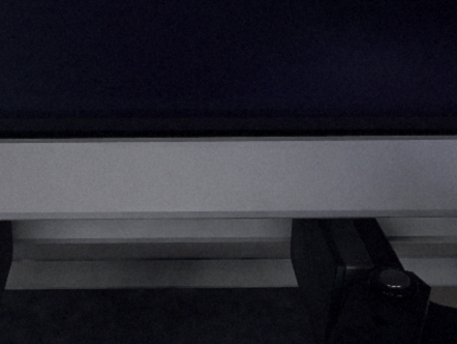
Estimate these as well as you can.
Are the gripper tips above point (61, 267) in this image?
yes
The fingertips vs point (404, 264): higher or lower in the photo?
higher
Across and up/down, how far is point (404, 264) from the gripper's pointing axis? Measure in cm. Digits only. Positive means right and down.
14.4, 16.0
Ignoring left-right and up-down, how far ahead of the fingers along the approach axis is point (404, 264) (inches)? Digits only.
8.5
